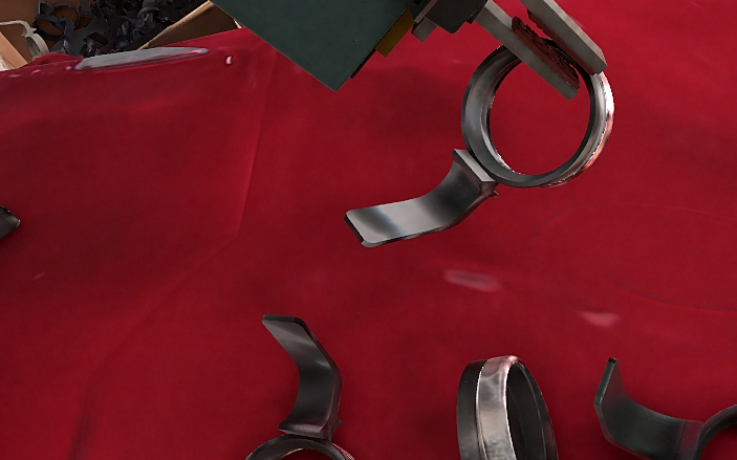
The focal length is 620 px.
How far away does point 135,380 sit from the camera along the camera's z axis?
1.297ft

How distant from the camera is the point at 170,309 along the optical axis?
414 millimetres

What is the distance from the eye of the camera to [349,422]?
1.127 feet

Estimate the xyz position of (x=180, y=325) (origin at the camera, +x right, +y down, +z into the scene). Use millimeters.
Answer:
(-120, 61, 405)

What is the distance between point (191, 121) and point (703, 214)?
0.368 metres

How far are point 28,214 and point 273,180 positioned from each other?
0.661 ft

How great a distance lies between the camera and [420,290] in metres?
0.369

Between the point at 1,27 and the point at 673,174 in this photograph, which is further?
the point at 1,27

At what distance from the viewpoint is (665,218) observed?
1.135 feet

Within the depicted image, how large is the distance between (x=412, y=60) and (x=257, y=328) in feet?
0.738

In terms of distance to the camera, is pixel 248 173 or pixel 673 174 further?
pixel 248 173

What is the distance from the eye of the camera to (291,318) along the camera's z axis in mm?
286

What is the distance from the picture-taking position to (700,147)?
14.19 inches

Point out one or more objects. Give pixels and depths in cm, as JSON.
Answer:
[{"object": "clamp", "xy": [490, 416], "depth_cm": 25.3}]

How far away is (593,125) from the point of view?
26.8 cm

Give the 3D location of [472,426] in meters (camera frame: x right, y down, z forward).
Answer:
(0.043, 0.082, 0.255)

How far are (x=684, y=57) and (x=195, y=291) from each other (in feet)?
1.172

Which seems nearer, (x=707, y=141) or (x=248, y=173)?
(x=707, y=141)
